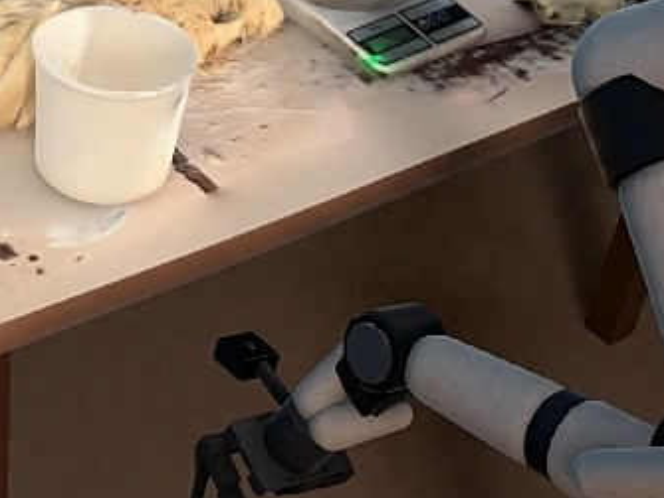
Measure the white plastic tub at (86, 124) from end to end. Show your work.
True span: about 17.8 cm
Opposite edges: (114, 6), (114, 204)
Apparent span = 204 - 6 = 198 px
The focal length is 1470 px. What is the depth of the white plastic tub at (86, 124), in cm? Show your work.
Depth = focal length * true span / apparent span = 1470 * 17.8 / 198 = 132.2 cm
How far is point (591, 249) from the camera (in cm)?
268.6
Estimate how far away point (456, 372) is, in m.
1.07
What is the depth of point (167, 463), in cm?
222.5
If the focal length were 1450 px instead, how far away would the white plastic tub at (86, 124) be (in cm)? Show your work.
Depth = focal length * true span / apparent span = 1450 * 17.8 / 198 = 130.4 cm
